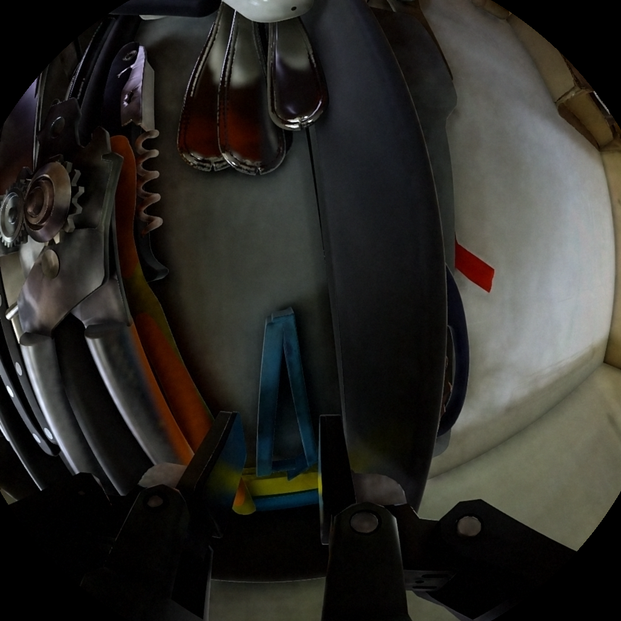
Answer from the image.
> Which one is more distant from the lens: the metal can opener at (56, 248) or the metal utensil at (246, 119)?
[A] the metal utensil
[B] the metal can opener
[A]
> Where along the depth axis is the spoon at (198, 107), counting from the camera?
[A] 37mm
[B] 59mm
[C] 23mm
[B]
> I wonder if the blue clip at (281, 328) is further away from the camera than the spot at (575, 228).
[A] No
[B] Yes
[A]
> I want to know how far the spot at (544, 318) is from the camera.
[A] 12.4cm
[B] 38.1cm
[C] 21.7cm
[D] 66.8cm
[A]
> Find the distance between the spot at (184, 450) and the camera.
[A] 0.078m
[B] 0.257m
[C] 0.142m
[A]
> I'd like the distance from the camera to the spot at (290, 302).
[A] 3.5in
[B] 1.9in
[A]
